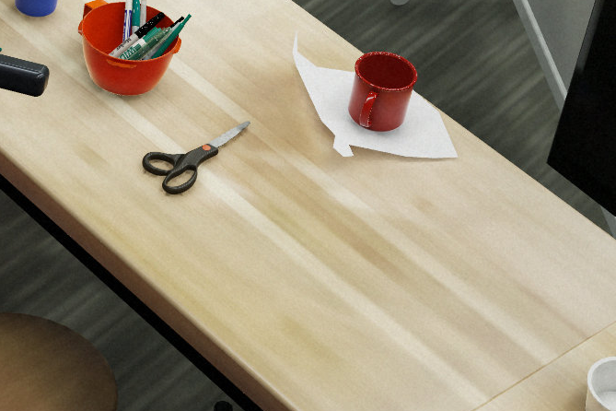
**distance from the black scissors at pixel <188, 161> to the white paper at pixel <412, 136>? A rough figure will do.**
1 foot

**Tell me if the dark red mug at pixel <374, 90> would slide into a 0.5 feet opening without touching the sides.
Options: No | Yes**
Yes

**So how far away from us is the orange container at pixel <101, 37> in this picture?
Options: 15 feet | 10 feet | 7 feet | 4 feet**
10 feet

